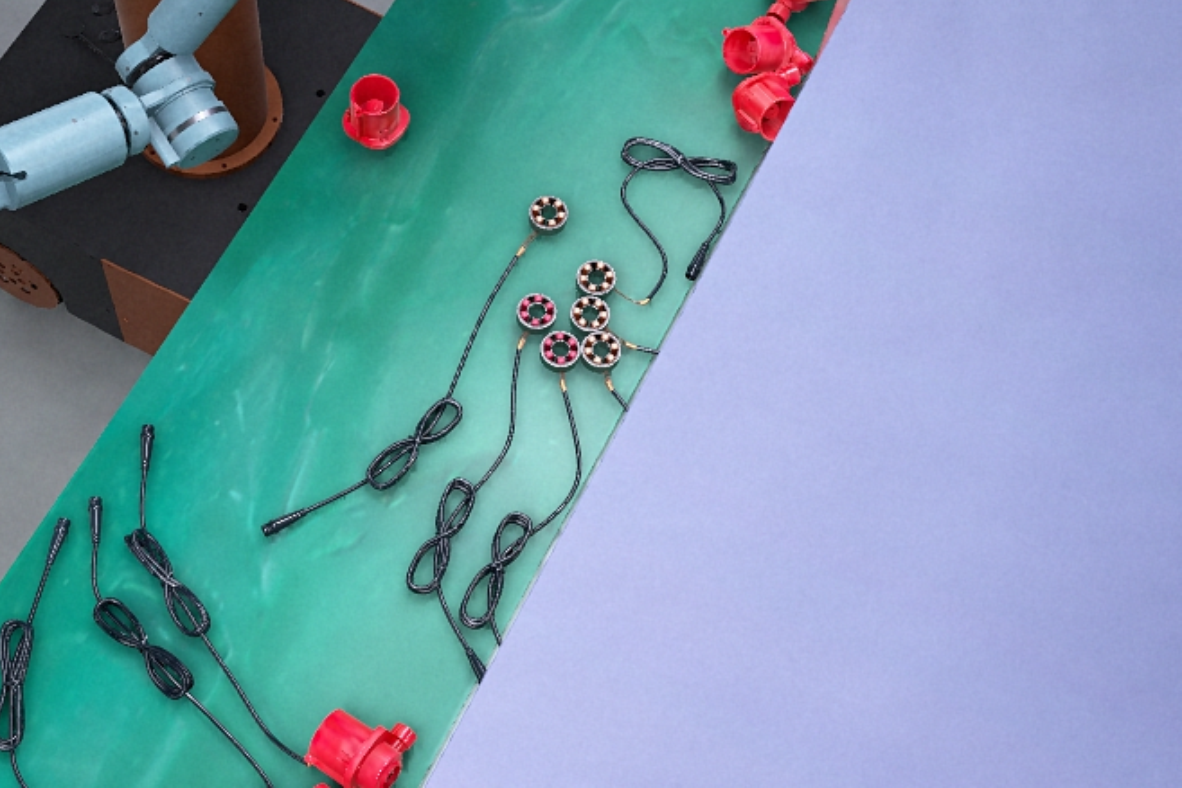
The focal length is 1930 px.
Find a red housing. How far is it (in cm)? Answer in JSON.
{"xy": [751, 45], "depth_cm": 184.2}
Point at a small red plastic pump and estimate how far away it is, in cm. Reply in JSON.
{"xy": [355, 763], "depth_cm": 150.8}
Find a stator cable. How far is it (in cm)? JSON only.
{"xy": [457, 483], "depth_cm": 166.5}
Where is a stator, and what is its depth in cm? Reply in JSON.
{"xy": [596, 265], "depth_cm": 176.2}
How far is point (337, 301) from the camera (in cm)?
174.7
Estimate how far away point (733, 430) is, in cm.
113.7
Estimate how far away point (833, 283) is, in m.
1.18
